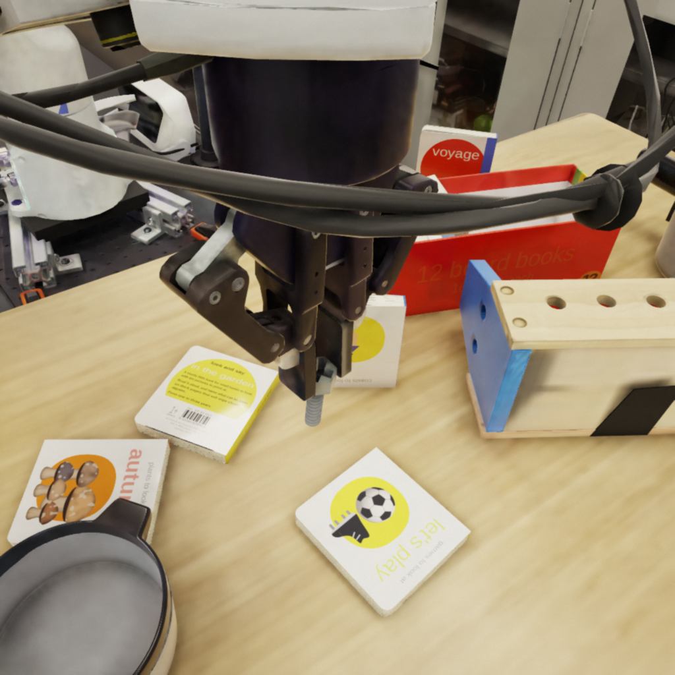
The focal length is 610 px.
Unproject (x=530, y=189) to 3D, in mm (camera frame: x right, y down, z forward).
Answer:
(219, -168, 690)

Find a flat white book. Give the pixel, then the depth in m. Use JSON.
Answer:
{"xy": [202, 381], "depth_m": 0.546}

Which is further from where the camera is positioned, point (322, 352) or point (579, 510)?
point (579, 510)

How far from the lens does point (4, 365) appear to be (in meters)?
0.57

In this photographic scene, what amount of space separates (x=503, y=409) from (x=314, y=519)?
0.577ft

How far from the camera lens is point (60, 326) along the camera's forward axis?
60.9 centimetres

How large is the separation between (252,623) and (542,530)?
226mm

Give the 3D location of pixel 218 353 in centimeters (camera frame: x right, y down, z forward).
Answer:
(-11.2, 1.5, 57.2)

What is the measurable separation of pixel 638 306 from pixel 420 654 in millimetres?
302

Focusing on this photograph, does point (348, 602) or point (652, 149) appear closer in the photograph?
point (652, 149)

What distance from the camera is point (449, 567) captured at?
1.453ft

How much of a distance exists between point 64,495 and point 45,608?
0.268ft

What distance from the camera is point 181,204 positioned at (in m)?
0.92

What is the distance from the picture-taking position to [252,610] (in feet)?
1.37

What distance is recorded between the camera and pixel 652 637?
16.22 inches

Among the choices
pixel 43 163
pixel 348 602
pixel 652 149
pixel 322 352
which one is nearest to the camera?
pixel 652 149

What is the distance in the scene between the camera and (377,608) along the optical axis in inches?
16.31

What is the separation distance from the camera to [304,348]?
0.894ft
